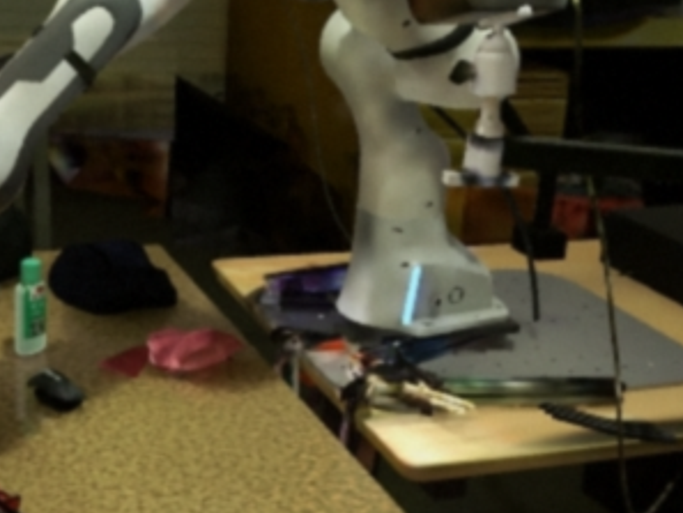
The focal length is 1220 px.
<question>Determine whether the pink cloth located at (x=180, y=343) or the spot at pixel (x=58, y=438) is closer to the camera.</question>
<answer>spot at pixel (x=58, y=438)</answer>
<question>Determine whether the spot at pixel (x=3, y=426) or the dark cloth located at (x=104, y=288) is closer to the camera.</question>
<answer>spot at pixel (x=3, y=426)</answer>
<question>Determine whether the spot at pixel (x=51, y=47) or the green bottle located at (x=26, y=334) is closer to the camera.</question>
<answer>spot at pixel (x=51, y=47)</answer>
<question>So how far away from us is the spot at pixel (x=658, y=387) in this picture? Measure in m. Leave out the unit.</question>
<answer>1.54</answer>
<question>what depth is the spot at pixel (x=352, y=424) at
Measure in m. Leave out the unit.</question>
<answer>1.41</answer>
